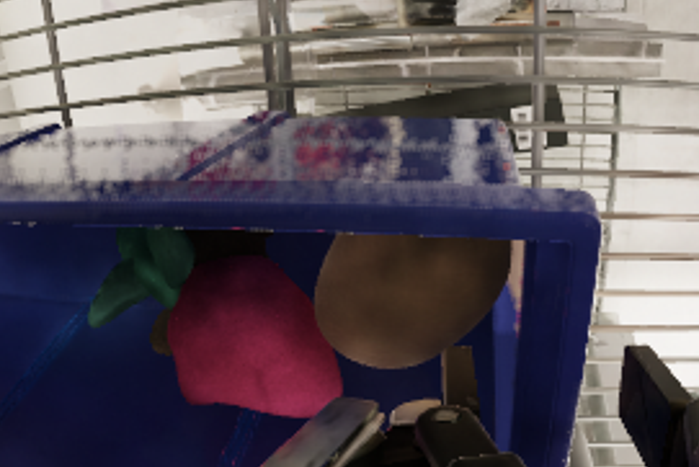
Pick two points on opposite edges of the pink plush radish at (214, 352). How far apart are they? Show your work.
Real size: about 6.1 cm
Endpoints: (197, 404), (248, 256)
Size in the image = sqrt((248 - 197)^2 + (404 - 256)^2) = 157 px
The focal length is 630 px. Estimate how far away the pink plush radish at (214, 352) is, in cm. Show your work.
Distance = focal length * real size / size in the image = 630 * 6.1 / 157 = 24.5 cm
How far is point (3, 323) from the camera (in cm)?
30.0
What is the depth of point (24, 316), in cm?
30.6
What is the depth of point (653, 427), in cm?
13.9
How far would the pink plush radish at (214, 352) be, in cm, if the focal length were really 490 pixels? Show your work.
Distance = focal length * real size / size in the image = 490 * 6.1 / 157 = 19.0 cm
